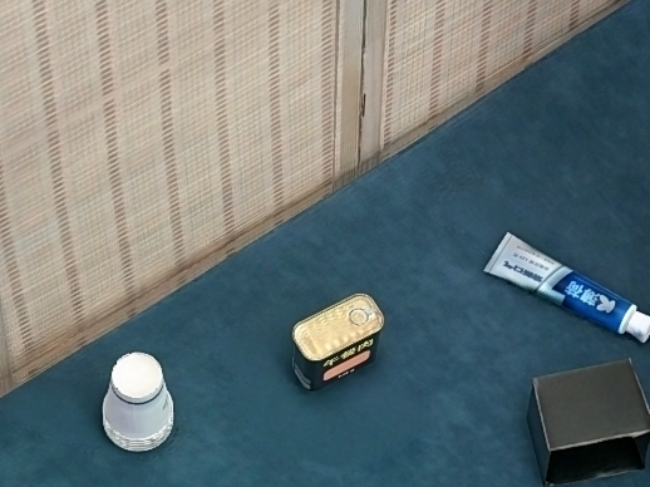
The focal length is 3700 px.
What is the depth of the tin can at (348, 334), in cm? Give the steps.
True size ≈ 11.3 cm
Edge pixels: (292, 364), (383, 317)
Size in the image = √((383 - 292)² + (364 - 317)²) = 102 px
Depth = focal length · true size / size in the image = 3700 · 11.3 / 102 = 409.9 cm
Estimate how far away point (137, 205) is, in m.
3.879
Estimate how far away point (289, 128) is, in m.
3.937
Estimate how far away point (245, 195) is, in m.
3.998
